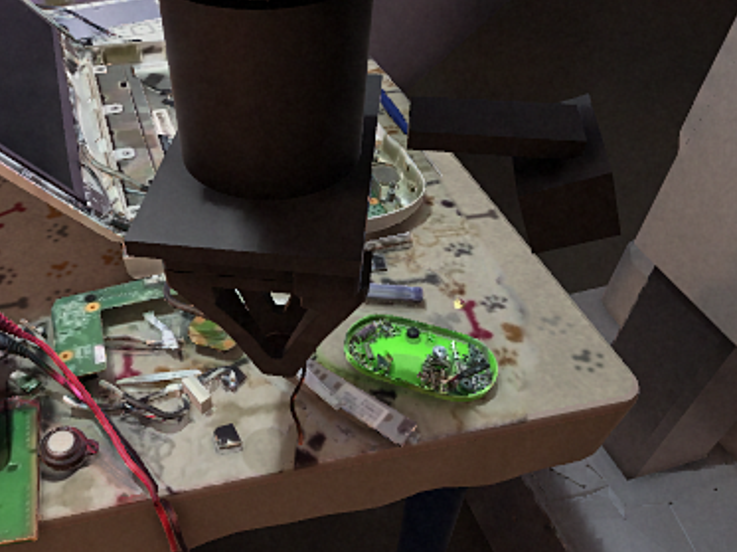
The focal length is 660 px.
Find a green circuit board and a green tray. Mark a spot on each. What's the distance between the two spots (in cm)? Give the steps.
Green circuit board: at (4, 489), depth ~ 29.6 cm
Green tray: at (390, 343), depth ~ 35.3 cm
Offset across the image ~ 19.3 cm
Depth offset = 35.3 - 29.6 = 5.7 cm
Total distance = sqrt(offset across the image**2 + depth offset**2) = sqrt(19.3**2 + 5.7**2) = 20.1 cm
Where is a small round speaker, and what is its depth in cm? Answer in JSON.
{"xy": [62, 452], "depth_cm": 30.4}
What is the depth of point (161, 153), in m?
0.443
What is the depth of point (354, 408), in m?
0.318
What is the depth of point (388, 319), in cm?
36.1
